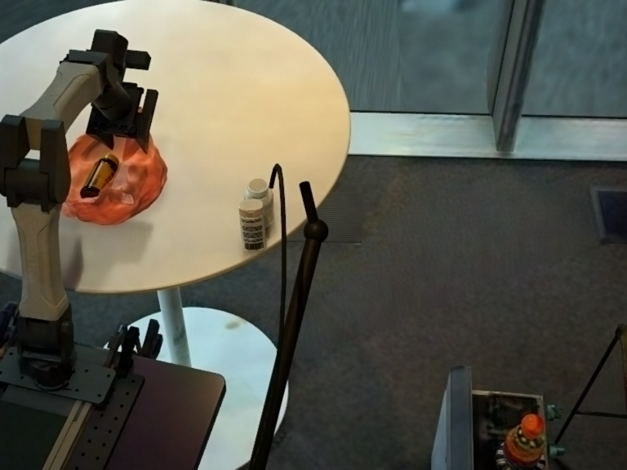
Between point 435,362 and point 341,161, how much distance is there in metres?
1.123

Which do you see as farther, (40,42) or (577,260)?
(577,260)

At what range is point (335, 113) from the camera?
2.197m

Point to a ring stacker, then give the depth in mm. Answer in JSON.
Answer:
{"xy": [523, 445], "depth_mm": 2301}

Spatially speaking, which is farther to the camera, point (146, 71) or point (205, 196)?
point (146, 71)

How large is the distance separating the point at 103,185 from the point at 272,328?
3.968ft

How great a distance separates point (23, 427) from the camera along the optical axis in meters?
1.659

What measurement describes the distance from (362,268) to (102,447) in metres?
1.699

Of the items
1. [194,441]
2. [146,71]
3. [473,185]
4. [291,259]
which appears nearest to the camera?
[194,441]

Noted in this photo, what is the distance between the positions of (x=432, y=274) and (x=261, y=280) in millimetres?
544

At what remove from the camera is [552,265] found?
3286mm

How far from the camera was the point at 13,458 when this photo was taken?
162.2 centimetres

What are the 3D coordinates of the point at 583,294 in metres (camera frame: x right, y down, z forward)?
(0.849, 0.186, 3.212)

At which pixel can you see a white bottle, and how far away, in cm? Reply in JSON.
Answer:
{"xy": [257, 243], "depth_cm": 192.2}

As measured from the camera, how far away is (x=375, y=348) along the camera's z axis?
3074mm

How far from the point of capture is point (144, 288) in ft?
6.199

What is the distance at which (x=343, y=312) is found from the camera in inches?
124.38

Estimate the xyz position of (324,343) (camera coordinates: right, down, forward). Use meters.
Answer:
(0.033, 0.329, 3.082)

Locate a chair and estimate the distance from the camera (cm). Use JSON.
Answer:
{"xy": [620, 333], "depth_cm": 226.1}

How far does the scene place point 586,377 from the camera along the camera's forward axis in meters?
3.013
